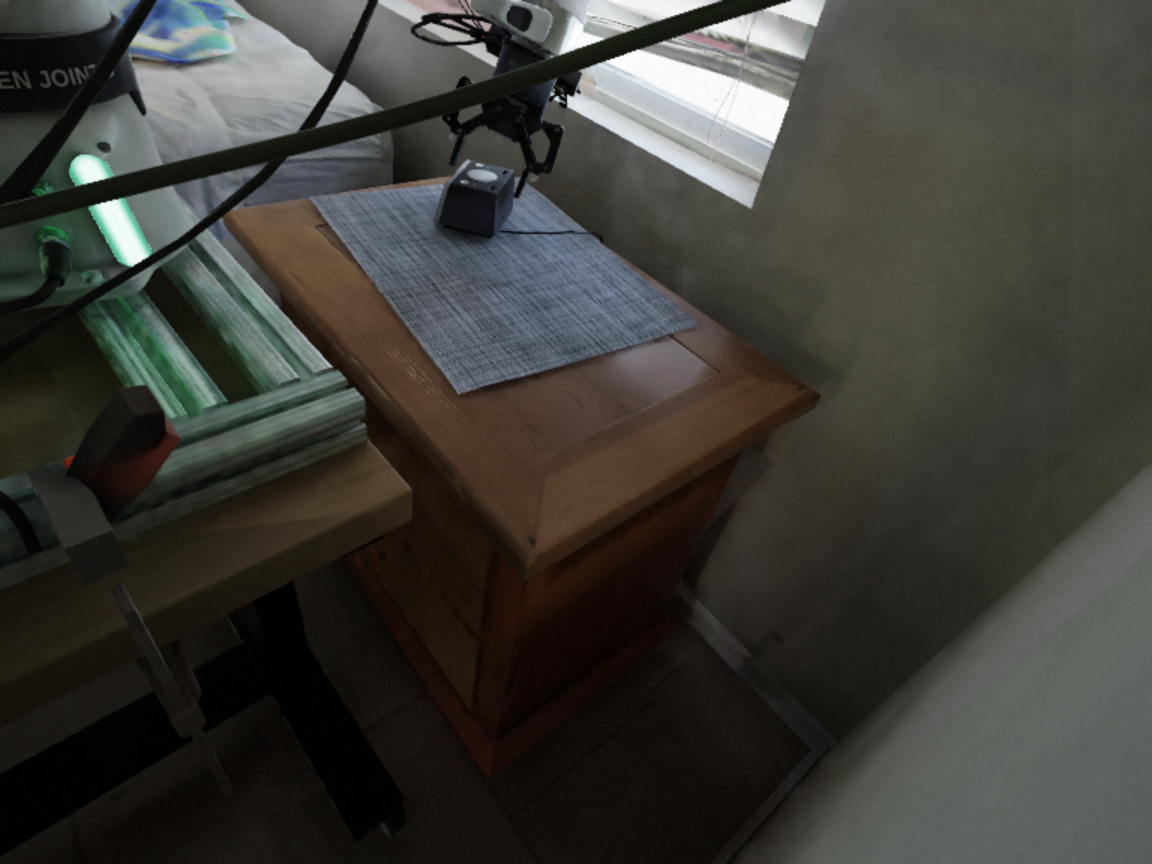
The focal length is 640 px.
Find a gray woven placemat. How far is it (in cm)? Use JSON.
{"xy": [441, 282], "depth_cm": 76.4}
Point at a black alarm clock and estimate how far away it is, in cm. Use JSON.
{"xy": [464, 195], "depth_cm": 82.0}
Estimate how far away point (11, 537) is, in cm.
30.1
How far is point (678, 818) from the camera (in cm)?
94.5
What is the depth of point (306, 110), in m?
1.154
